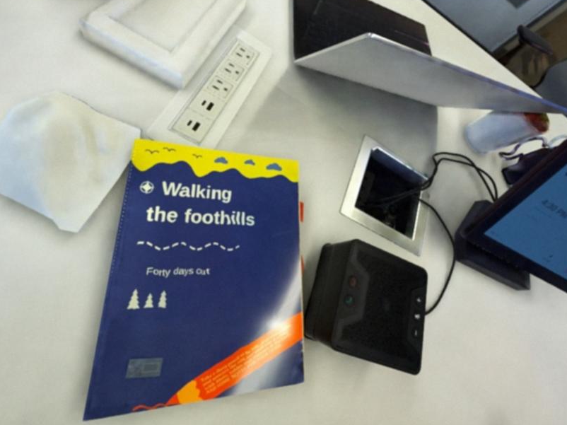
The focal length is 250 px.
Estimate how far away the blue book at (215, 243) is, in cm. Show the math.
True size ≈ 24.0 cm
Endpoints: (193, 402), (228, 152)
Size in the image = √((228 − 193)² + (402 − 152)²) = 252 px
Distance = focal length × true size ÷ size in the image = 250 × 24.0 ÷ 252 = 23.8 cm
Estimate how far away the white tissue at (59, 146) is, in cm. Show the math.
True size ≈ 11.5 cm
Endpoints: (27, 206), (84, 102)
Size in the image = √((84 − 27)² + (206 − 102)²) = 119 px
Distance = focal length × true size ÷ size in the image = 250 × 11.5 ÷ 119 = 24.2 cm
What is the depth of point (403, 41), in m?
0.550
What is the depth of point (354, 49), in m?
0.267
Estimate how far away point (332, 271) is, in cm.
29.9
